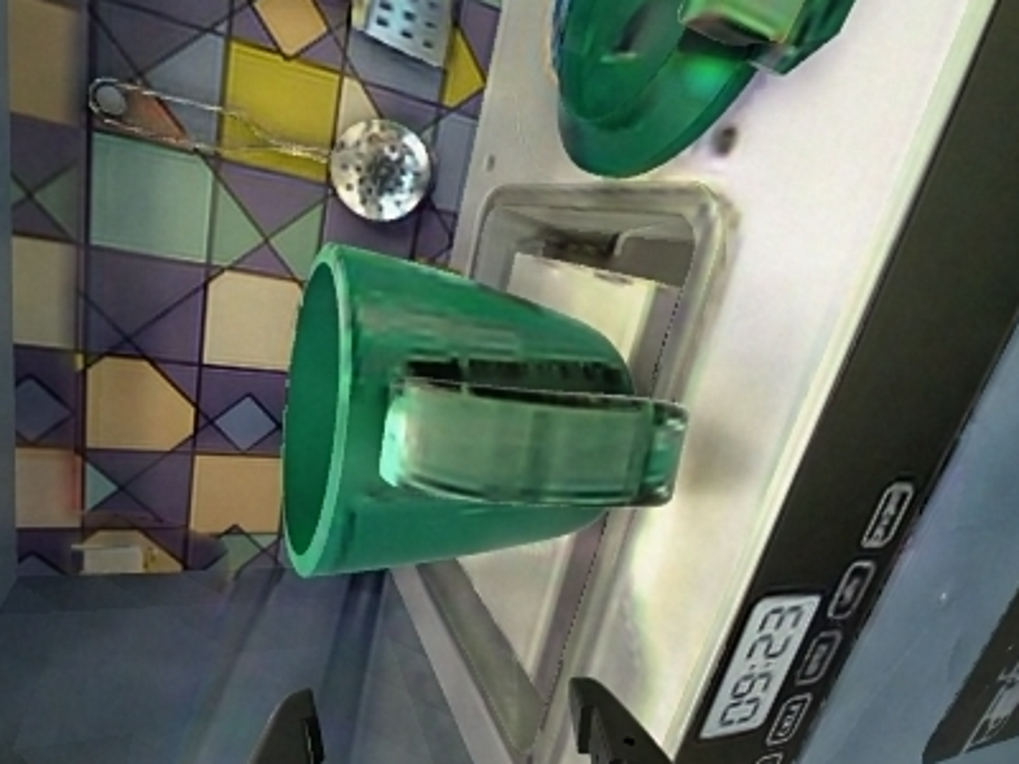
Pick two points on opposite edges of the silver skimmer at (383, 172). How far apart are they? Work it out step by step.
True size ≈ 4.7 cm
Edge pixels: (344, 133), (414, 204)
Size in pixels = √((414 − 344)² + (204 − 133)²) = 100 px
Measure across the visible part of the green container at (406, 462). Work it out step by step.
True size ≈ 7.9 cm
Edge pixels: (451, 557), (510, 293)
Size in pixels = √((510 − 451)² + (557 − 293)²) = 271 px
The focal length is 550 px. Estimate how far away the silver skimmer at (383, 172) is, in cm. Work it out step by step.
Depth = focal length × true size ÷ size in pixels = 550 × 4.7 ÷ 100 = 25.9 cm
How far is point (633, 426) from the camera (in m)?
0.118
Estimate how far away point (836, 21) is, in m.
0.123
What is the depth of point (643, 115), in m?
0.158
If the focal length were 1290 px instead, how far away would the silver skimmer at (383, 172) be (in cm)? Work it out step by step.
Depth = focal length × true size ÷ size in pixels = 1290 × 4.7 ÷ 100 = 60.6 cm
